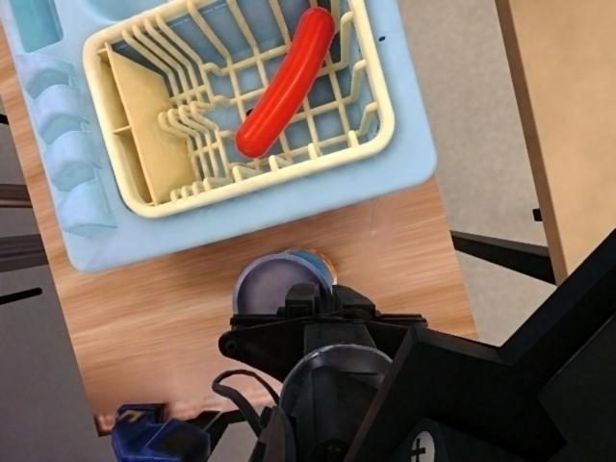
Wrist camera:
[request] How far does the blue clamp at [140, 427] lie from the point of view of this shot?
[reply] 27.3 centimetres
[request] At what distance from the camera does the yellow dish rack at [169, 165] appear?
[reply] 22.3 centimetres
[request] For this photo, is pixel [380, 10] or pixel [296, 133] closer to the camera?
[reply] pixel [380, 10]
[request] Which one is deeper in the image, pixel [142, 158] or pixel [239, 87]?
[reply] pixel [239, 87]
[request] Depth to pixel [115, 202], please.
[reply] 21.7 centimetres
